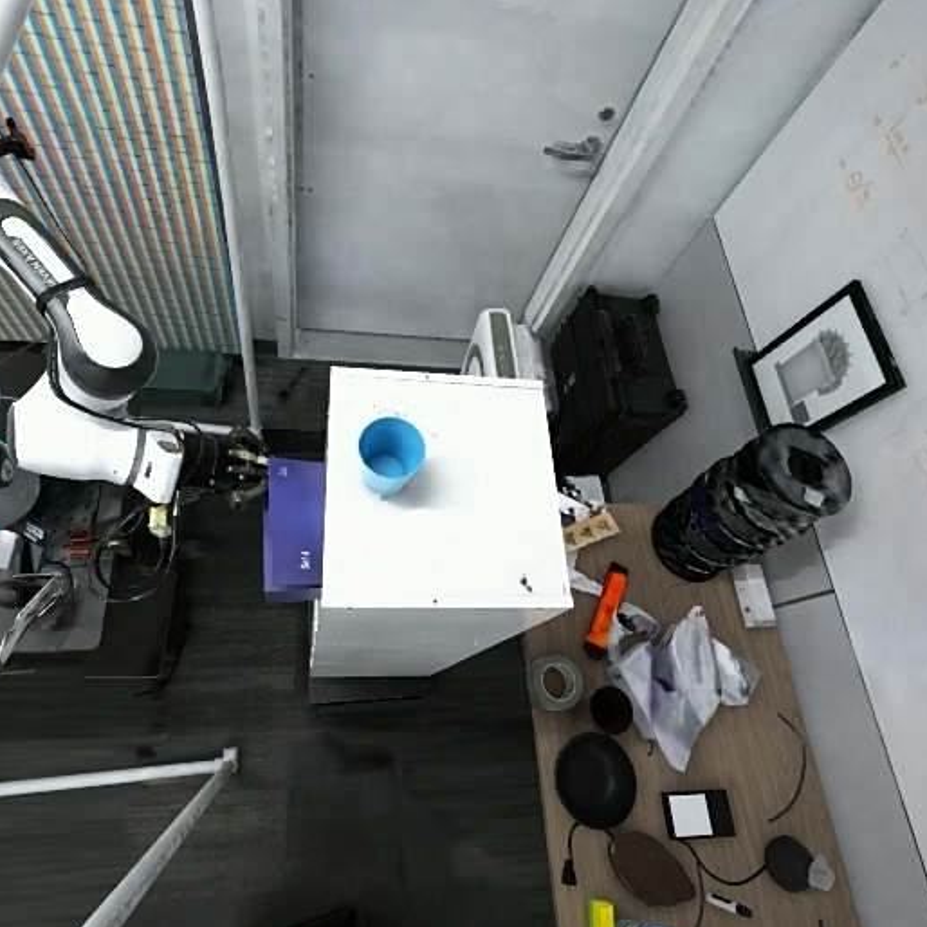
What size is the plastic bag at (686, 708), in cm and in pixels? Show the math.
Actual span ≈ 30.3 cm
Edges: (686, 615), (686, 766)
Span in the image = 766 - 615 = 151 px
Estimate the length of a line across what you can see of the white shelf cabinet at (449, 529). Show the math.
Actual span ≈ 29.4 cm
Edges: (324, 521), (562, 537)
Span in the image = sqrt((562 - 324)^2 + (537 - 521)^2) = 239 px
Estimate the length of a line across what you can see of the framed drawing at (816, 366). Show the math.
Actual span ≈ 32.5 cm
Edges: (757, 396), (883, 333)
Span in the image = sqrt((883 - 757)^2 + (396 - 333)^2) = 141 px
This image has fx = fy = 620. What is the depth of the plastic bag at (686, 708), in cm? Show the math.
Distance = focal length * actual span / span in the image = 620 * 30.3 / 151 = 124.4 cm
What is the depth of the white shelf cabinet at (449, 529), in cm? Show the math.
Distance = focal length * actual span / span in the image = 620 * 29.4 / 239 = 76.3 cm
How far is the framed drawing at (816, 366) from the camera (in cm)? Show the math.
Distance = focal length * actual span / span in the image = 620 * 32.5 / 141 = 142.9 cm
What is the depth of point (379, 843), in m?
1.77
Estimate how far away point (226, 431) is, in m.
2.21
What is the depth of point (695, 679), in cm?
131.1
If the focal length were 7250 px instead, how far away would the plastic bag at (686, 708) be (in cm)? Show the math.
Distance = focal length * actual span / span in the image = 7250 * 30.3 / 151 = 1454.8 cm
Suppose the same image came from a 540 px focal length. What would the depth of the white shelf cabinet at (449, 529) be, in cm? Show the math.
Distance = focal length * actual span / span in the image = 540 * 29.4 / 239 = 66.4 cm
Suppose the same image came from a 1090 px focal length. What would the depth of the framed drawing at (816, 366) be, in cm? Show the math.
Distance = focal length * actual span / span in the image = 1090 * 32.5 / 141 = 251.2 cm
